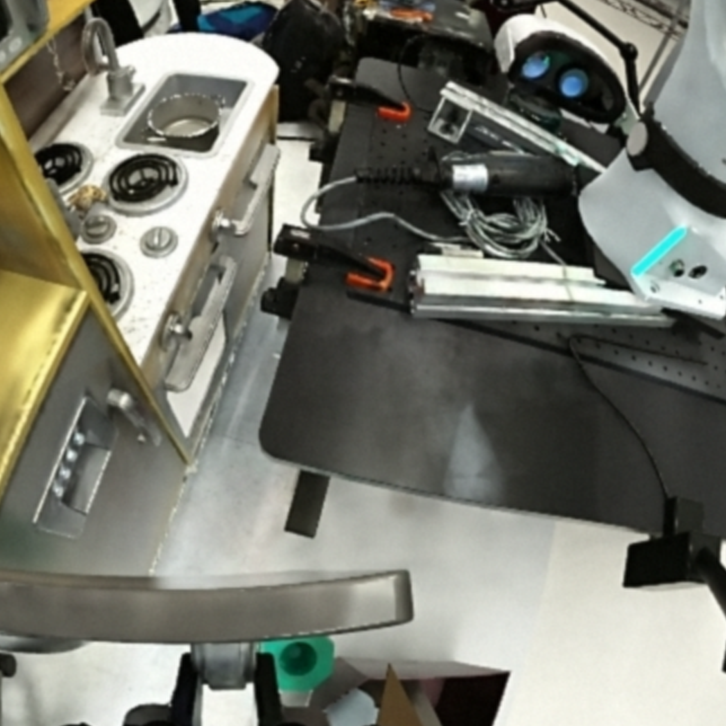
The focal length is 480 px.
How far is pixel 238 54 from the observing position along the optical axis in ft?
2.63

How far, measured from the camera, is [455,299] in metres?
0.40

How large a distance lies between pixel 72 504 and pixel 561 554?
1.11 meters

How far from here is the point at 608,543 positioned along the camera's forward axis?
44.86 inches

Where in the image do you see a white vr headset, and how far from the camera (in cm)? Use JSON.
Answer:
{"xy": [543, 42], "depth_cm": 46.1}

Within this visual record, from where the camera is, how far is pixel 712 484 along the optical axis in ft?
1.44

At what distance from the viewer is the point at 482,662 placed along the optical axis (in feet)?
3.15

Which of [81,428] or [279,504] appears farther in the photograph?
[279,504]

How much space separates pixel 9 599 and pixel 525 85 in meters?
0.67

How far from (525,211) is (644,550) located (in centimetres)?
36.9

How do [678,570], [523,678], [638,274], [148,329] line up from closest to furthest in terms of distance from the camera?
1. [678,570]
2. [638,274]
3. [148,329]
4. [523,678]

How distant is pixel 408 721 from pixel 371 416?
0.35 metres

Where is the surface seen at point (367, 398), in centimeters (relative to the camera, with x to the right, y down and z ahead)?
(0.4, 2.9, 39.7)

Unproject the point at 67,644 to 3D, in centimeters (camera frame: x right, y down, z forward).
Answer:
(-6.8, 7.2, 8.9)

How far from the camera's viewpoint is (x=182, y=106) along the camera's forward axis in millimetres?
747

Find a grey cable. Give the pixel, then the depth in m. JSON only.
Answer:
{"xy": [525, 207], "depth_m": 0.492}

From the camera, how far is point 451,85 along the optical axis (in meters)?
0.54

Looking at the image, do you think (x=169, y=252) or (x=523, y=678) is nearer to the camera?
(x=169, y=252)

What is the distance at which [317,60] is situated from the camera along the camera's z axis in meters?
1.33
